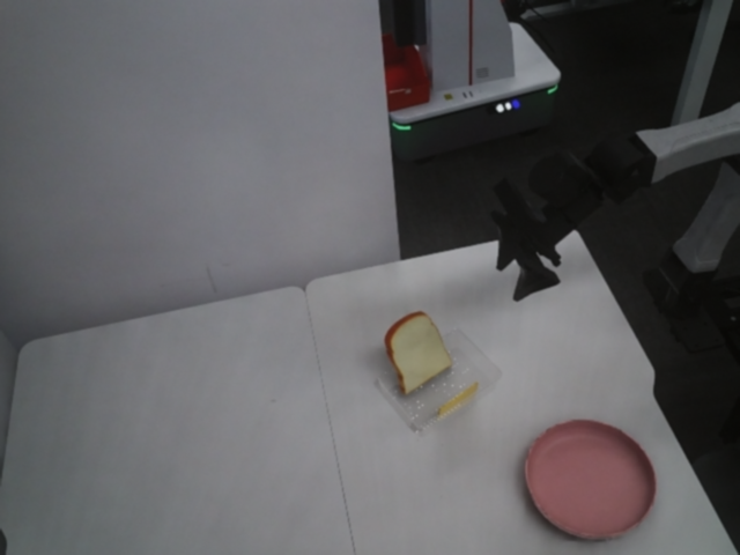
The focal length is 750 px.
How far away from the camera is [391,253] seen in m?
1.59

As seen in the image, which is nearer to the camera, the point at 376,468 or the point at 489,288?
the point at 376,468

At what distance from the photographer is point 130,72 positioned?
45.69 inches

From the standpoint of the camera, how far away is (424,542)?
120.5 centimetres

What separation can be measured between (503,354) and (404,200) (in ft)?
4.78

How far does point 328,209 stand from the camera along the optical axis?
1460mm

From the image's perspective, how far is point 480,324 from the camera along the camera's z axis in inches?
58.27

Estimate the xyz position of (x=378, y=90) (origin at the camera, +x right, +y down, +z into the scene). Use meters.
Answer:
(0.015, -0.320, 1.281)

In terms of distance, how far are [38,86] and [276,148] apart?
39.3 centimetres

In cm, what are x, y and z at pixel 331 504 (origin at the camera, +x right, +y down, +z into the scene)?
(-6.5, 38.4, 126.1)

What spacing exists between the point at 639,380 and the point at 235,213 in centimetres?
81.2

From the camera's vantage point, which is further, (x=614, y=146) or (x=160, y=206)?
(x=160, y=206)

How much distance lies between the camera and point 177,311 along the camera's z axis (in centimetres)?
157.3

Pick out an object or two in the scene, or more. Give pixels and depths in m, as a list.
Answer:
- bread slice [428, 350]: 1.370 m
- pink round plate [567, 471]: 1.259 m

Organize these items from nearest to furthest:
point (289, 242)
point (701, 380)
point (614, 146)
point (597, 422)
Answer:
point (614, 146), point (597, 422), point (289, 242), point (701, 380)

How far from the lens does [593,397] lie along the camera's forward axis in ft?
4.43

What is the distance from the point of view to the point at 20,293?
1452 millimetres

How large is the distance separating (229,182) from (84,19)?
37.5cm
